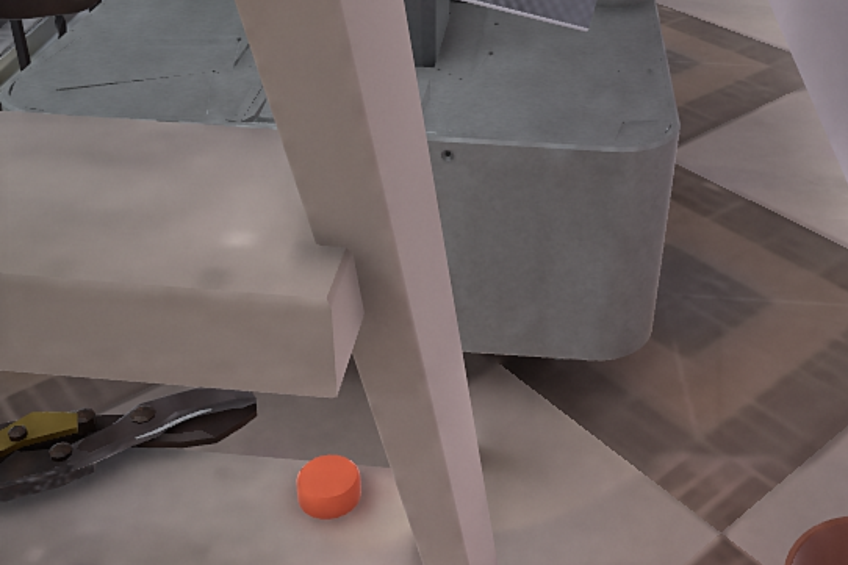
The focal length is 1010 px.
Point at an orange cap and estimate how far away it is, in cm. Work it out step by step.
Location: (324, 475)
Edges: (297, 487), (361, 487)
Span in pixels = 361 − 297 = 64 px
Physical span ≈ 2.8 cm
Distance from the camera = focal length × physical span ÷ span in pixels = 1010 × 2.8 ÷ 64 = 44.2 cm
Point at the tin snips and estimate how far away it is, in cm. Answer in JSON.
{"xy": [190, 417], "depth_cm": 48.2}
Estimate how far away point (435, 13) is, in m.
0.79
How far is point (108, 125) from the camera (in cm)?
29.8
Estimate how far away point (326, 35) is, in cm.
19.2
